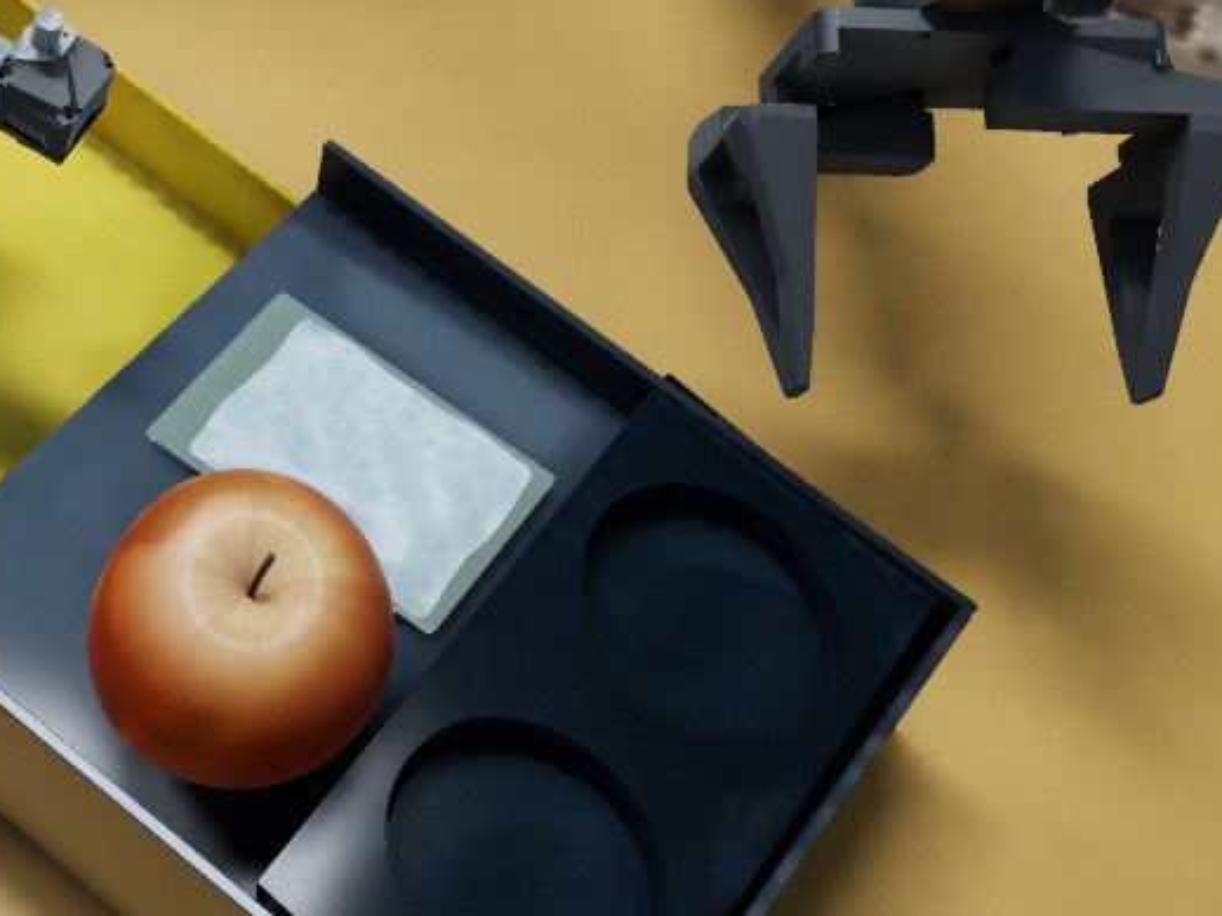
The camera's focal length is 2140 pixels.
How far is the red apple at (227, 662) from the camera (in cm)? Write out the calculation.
Actual size: about 8.1 cm
Endpoints: (172, 774), (315, 487)
Size in pixels = sqrt((315 - 172)^2 + (774 - 487)^2) = 321 px
Distance = focal length * actual size / size in pixels = 2140 * 8.1 / 321 = 54.0 cm
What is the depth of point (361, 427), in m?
0.628
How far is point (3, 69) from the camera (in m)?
0.572
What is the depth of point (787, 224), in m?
0.577
